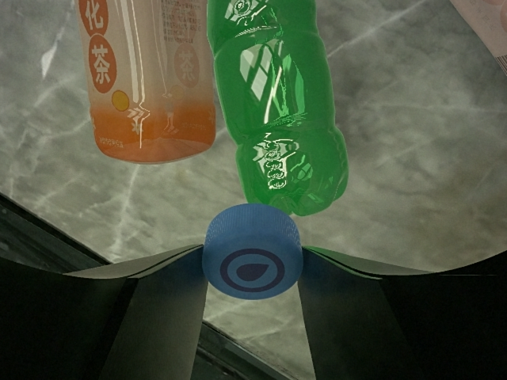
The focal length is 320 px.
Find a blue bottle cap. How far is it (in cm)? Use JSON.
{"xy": [249, 266], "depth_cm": 9.9}
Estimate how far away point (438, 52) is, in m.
0.18
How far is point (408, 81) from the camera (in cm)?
18.9
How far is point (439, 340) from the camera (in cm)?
3.3
